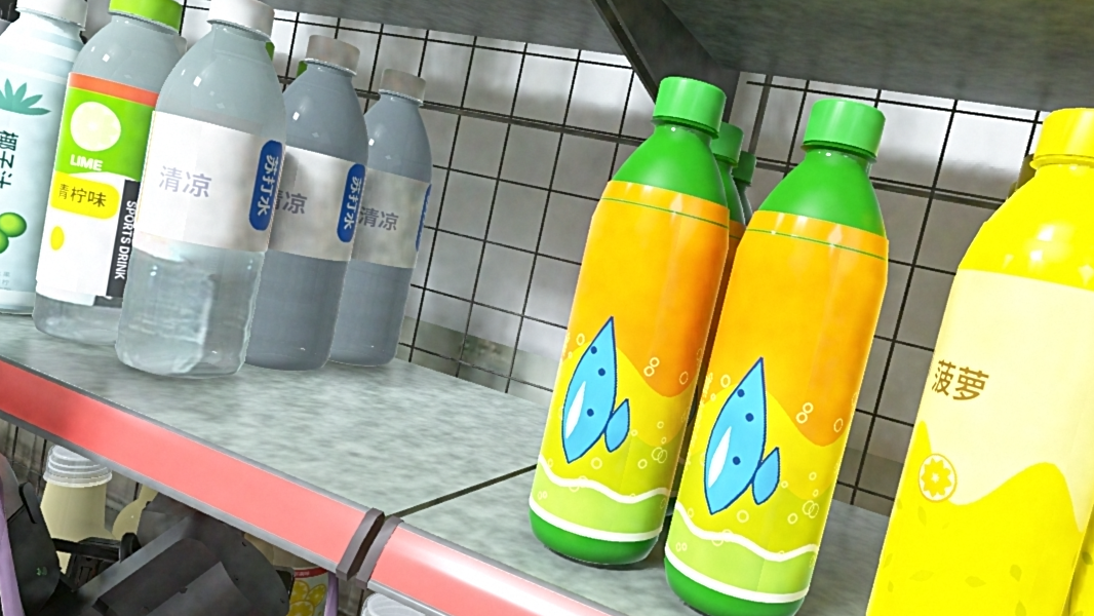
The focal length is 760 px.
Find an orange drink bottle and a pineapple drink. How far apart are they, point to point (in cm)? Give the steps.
Orange drink bottle: at (727, 545), depth ≈ 29.8 cm
Pineapple drink: at (1038, 415), depth ≈ 26.3 cm
Gap in the image plane ≈ 11.9 cm
Depth gap = 29.8 - 26.3 = 3.5 cm
Distance = sqrt(gap in the image plane^2 + depth gap^2) = sqrt(11.9^2 + 3.5^2) = 12.4 cm
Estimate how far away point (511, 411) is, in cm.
57.7
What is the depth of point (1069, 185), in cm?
27.3
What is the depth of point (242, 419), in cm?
41.8
